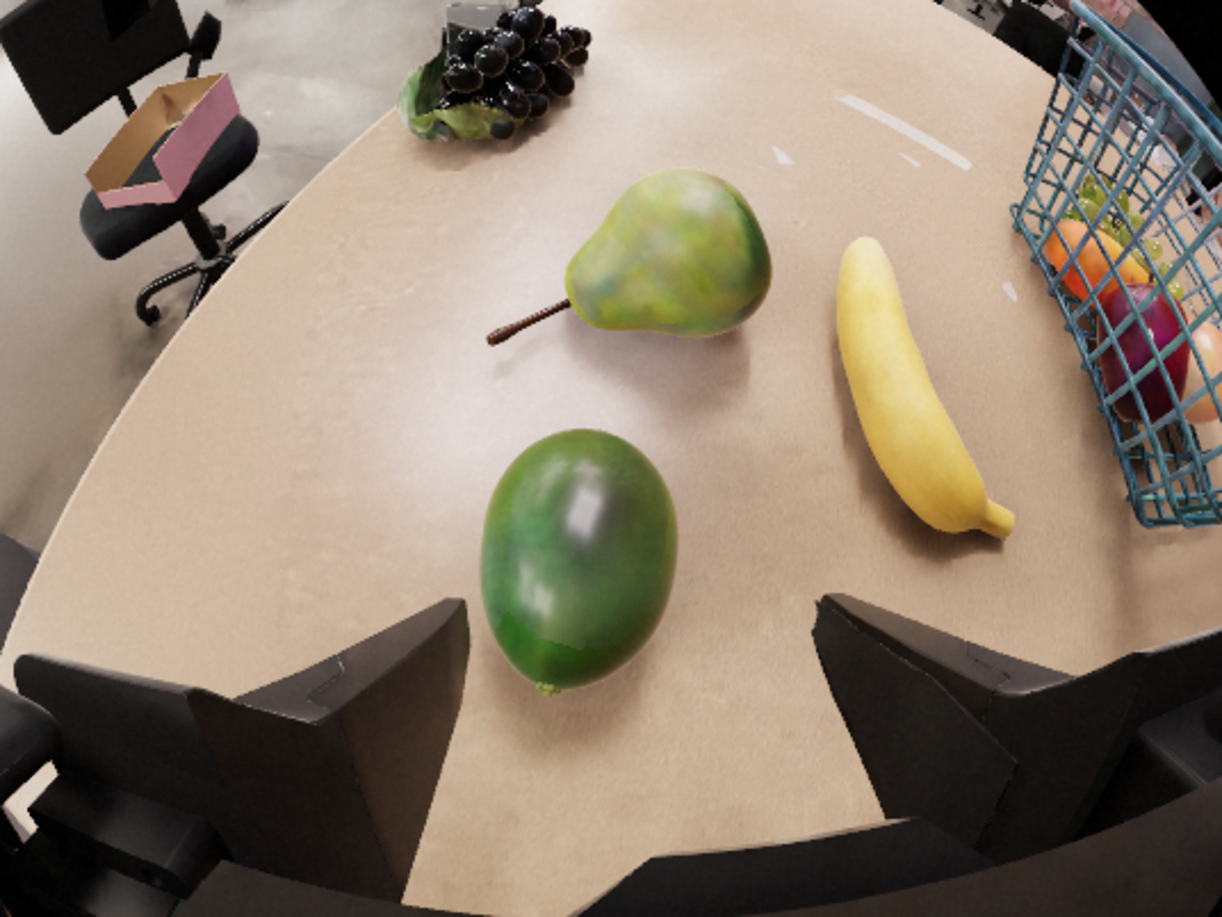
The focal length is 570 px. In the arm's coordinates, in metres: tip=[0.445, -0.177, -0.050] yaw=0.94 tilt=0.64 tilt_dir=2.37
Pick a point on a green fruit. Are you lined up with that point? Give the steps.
Green fruit: at (575, 571)
Going straight down, the gripper lands at: (619, 644)
Offset right in the image ≈ -0.012 m
Offset up in the image ≈ 0.017 m
Image right, in the arm's axes = (cos(yaw), sin(yaw)) = (cos(0.94), sin(0.94)) = (0.590, 0.808)
Image up, in the arm's axes = (-sin(yaw), cos(yaw)) = (-0.808, 0.590)
Move = offset right * image right + offset up * image up = -0.012 * (0.590, 0.808) + 0.017 * (-0.808, 0.590) = (-0.021, 0.000) m
Target = tip + move = (0.445, -0.177) + (-0.021, 0.000) = (0.424, -0.177) m
Length of the move = sqrt((-0.021)^2 + 0.000^2) = 0.021 m
Lined up (within 0.02 m)? 0.021 >= 0.02, so no
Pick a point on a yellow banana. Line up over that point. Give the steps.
Yellow banana: at (881, 325)
Going straight down, the gripper lands at: (619, 644)
Offset right in the image ≈ 0.113 m
Offset up in the image ≈ 0.123 m
Image right, in the arm's axes = (cos(yaw), sin(yaw)) = (cos(0.94), sin(0.94)) = (0.590, 0.808)
Image up, in the arm's axes = (-sin(yaw), cos(yaw)) = (-0.808, 0.590)
Move = offset right * image right + offset up * image up = 0.113 * (0.590, 0.808) + 0.123 * (-0.808, 0.590) = (-0.033, 0.164) m
Target = tip + move = (0.445, -0.177) + (-0.033, 0.164) = (0.412, -0.013) m
Length of the move = sqrt((-0.033)^2 + 0.164^2) = 0.167 m
Lined up before the move (within 0.02 m)? 0.167 >= 0.02, so no
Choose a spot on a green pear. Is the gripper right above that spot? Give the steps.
Green pear: at (687, 277)
Going straight down, the gripper lands at: (619, 644)
Offset right in the image ≈ 0.025 m
Offset up in the image ≈ 0.120 m
Image right, in the arm's axes = (cos(yaw), sin(yaw)) = (cos(0.94), sin(0.94)) = (0.590, 0.808)
Image up, in the arm's axes = (-sin(yaw), cos(yaw)) = (-0.808, 0.590)
Move = offset right * image right + offset up * image up = 0.025 * (0.590, 0.808) + 0.120 * (-0.808, 0.590) = (-0.082, 0.091) m
Target = tip + move = (0.445, -0.177) + (-0.082, 0.091) = (0.363, -0.086) m
Length of the move = sqrt((-0.082)^2 + 0.091^2) = 0.122 m
Lined up (within 0.02 m)? 0.122 >= 0.02, so no
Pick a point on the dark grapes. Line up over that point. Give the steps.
Dark grapes: at (500, 51)
Going straight down, the gripper lands at: (619, 644)
Offset right in the image ≈ -0.053 m
Offset up in the image ≈ 0.277 m
Image right, in the arm's axes = (cos(yaw), sin(yaw)) = (cos(0.94), sin(0.94)) = (0.590, 0.808)
Image up, in the arm's axes = (-sin(yaw), cos(yaw)) = (-0.808, 0.590)
Move = offset right * image right + offset up * image up = -0.053 * (0.590, 0.808) + 0.277 * (-0.808, 0.590) = (-0.255, 0.121) m
Target = tip + move = (0.445, -0.177) + (-0.255, 0.121) = (0.190, -0.056) m
Length of the move = sqrt((-0.255)^2 + 0.121^2) = 0.282 m
Lined up before the move (within 0.02 m)? 0.282 >= 0.02, so no
